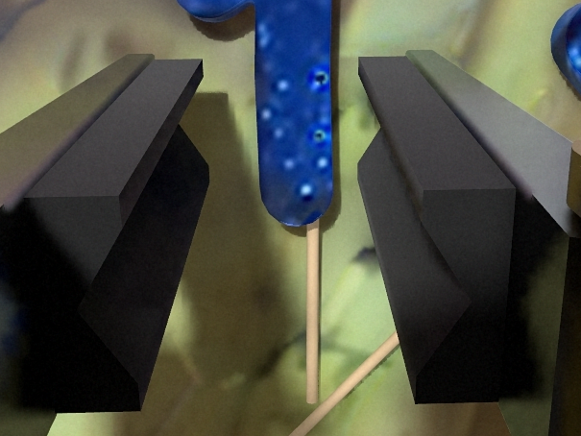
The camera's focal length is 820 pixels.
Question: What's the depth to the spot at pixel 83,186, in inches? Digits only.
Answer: 2.7

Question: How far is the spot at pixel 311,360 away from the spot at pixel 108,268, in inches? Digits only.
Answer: 2.9

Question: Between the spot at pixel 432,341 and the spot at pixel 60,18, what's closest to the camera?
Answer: spot at pixel 432,341

